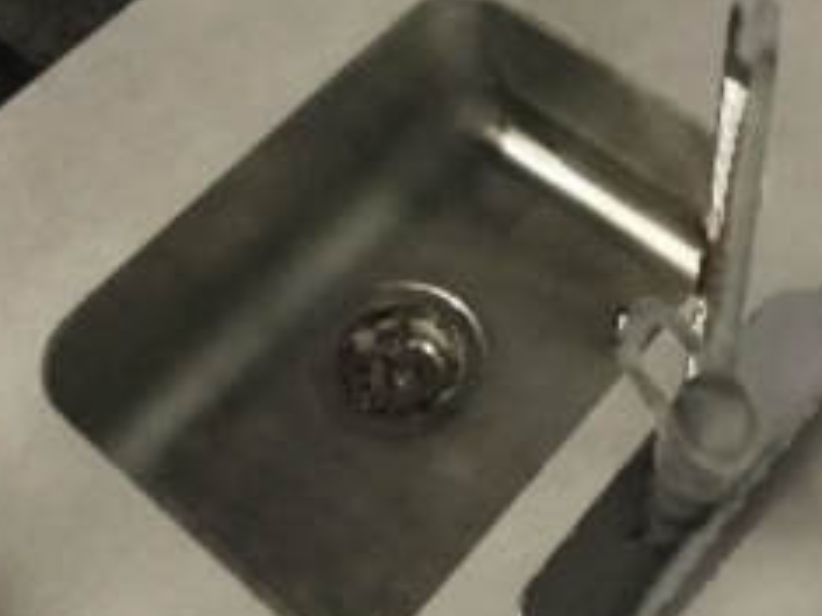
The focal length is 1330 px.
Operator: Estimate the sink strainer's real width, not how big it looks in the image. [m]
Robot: Close to 0.078 m.
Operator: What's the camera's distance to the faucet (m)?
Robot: That's 0.707 m.
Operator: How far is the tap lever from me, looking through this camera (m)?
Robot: 0.591 m from the camera.
